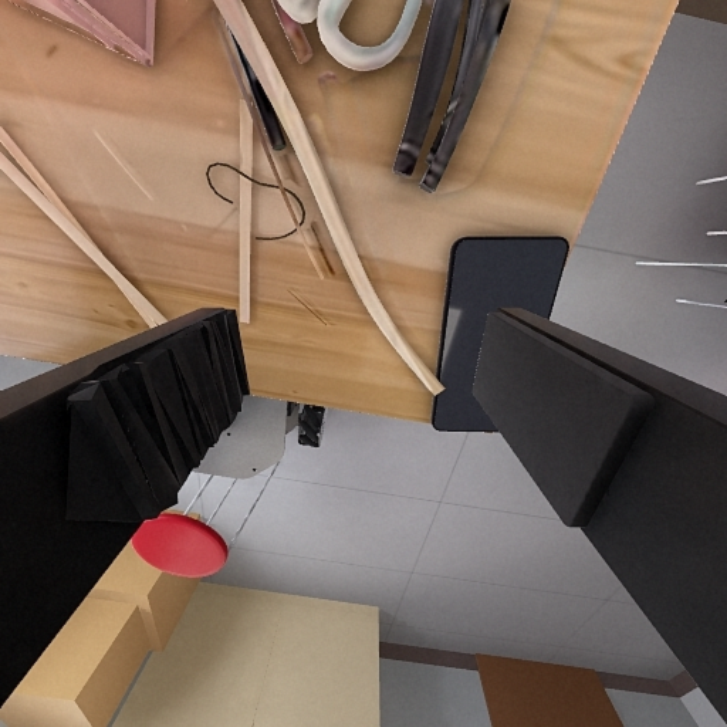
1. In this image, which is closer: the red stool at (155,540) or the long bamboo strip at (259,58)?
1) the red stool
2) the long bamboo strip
2
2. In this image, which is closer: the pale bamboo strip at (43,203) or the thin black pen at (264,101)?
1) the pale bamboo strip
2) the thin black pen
2
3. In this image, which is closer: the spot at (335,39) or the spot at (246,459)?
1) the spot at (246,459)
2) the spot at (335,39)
2
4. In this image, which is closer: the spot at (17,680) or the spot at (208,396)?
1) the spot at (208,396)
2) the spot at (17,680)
2
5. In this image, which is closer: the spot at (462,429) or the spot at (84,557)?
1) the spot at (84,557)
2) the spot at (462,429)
1
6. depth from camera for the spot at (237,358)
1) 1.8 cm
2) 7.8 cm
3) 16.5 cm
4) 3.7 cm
2
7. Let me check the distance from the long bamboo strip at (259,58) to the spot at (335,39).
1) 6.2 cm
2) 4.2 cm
2
